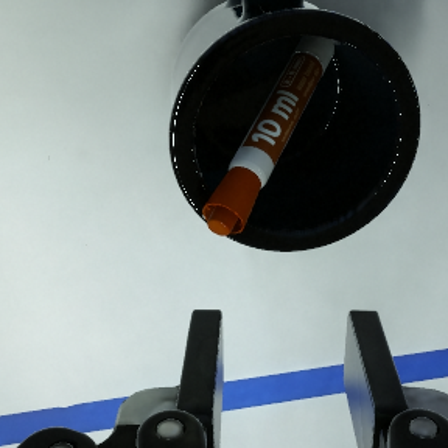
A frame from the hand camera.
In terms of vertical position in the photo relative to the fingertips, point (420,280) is further up.
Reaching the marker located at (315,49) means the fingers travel 0.023 meters to the right, 0.033 meters up and 0.190 meters forward.
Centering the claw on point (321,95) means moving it 0.029 meters to the right and 0.005 meters up.
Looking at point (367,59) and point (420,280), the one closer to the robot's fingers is point (367,59).
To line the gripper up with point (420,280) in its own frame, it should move 0.098 meters to the right and 0.119 meters down.
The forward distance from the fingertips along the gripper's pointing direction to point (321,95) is 0.211 meters.
